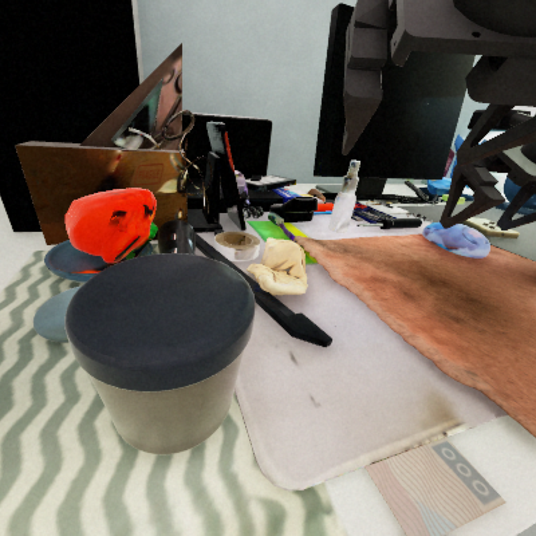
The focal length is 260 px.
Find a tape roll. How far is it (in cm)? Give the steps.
Pixel: (245, 247)
Opposite edges: (214, 246), (259, 246)
Span in pixels = 259 - 214 = 45 px
Physical span ≈ 5.4 cm
Distance = focal length * physical span / span in pixels = 260 * 5.4 / 45 = 31.2 cm
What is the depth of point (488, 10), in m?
0.116
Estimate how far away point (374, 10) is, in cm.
15.4
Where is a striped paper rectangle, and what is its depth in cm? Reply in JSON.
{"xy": [437, 491], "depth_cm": 12.5}
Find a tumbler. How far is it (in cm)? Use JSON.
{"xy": [134, 420], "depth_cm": 11.0}
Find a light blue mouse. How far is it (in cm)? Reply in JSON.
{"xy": [468, 245], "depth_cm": 35.4}
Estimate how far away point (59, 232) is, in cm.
31.1
